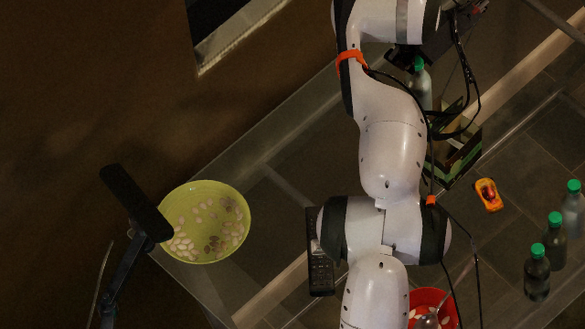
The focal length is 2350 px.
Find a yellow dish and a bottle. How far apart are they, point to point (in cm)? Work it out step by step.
Yellow dish: pixel (190, 195), depth ≈ 456.2 cm
Bottle: pixel (536, 283), depth ≈ 431.7 cm
Offset in the image plane ≈ 66.3 cm
Depth offset = 456.2 - 431.7 = 24.5 cm
Straight-line distance = √(offset in the image plane² + depth offset²) = √(66.3² + 24.5²) = 70.7 cm
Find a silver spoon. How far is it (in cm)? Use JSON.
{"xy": [430, 323], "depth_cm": 436.6}
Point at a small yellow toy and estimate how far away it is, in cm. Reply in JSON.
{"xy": [491, 206], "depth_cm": 447.7}
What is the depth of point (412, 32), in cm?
397.0
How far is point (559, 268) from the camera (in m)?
4.404
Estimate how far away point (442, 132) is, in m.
4.481
